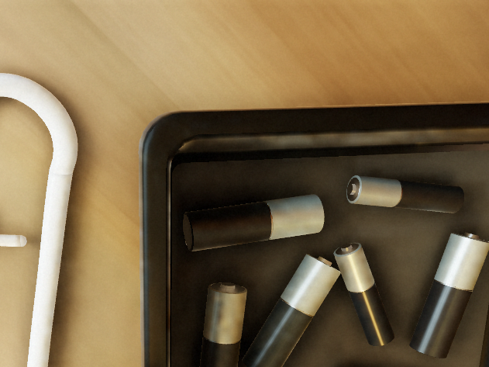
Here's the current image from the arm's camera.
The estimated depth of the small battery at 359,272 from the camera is 23.0 cm.
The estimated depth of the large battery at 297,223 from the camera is 21.7 cm.
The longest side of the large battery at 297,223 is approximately 5.1 cm.
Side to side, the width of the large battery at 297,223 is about 1.4 cm.
